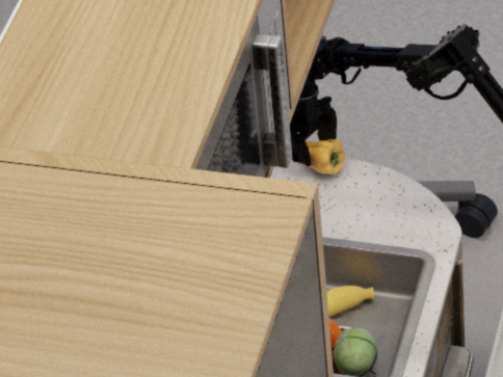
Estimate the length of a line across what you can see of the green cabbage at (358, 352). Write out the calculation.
Real size ≈ 5.4 cm
Opposite edges: (334, 345), (374, 358)
Apparent size = sqrt((374 - 334)^2 + (358 - 345)^2) = 42 px
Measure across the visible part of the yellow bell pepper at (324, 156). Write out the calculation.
Real size ≈ 5.1 cm
Opposite edges: (310, 158), (345, 155)
Apparent size = sqrt((345 - 310)^2 + (158 - 155)^2) = 35 px
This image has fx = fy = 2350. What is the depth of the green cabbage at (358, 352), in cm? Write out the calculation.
Distance from the camera = focal length * real size / apparent size = 2350 * 5.4 / 42 = 302.1 cm
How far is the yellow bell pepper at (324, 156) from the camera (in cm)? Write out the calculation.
Distance from the camera = focal length * real size / apparent size = 2350 * 5.1 / 35 = 342.4 cm
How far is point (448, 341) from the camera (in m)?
3.231
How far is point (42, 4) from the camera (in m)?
2.555
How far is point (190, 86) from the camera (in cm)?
242.4
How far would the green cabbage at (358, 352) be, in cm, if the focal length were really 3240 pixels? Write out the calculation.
Distance from the camera = focal length * real size / apparent size = 3240 * 5.4 / 42 = 416.6 cm
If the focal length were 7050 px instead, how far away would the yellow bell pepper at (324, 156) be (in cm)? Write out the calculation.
Distance from the camera = focal length * real size / apparent size = 7050 * 5.1 / 35 = 1027.3 cm
